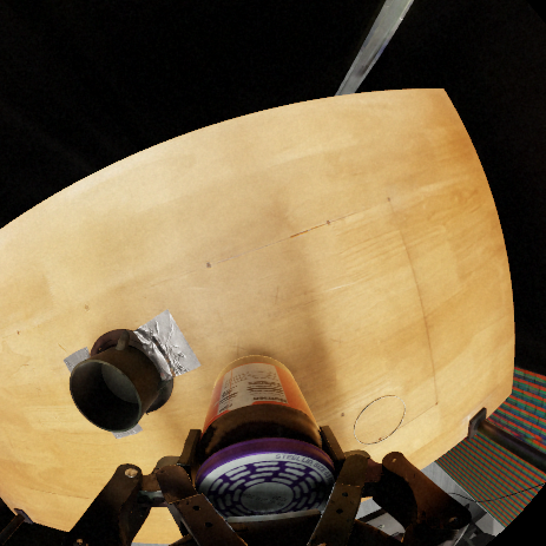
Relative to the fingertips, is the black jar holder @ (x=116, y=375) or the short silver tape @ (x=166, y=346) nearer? The short silver tape is closer.
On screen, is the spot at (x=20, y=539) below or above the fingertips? The spot at (x=20, y=539) appears below the fingertips in the image.
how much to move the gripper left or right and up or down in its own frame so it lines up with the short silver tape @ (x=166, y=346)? The sideways and vertical offset from the gripper's axis to the short silver tape @ (x=166, y=346) is 3.7 inches to the left and 1.0 inches up.
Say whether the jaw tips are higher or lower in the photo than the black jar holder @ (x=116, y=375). The jaw tips are lower in the photo.
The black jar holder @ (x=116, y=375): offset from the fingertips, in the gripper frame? The gripper should go 6.2 inches to the left, 0.6 inches down and 4.7 inches forward.
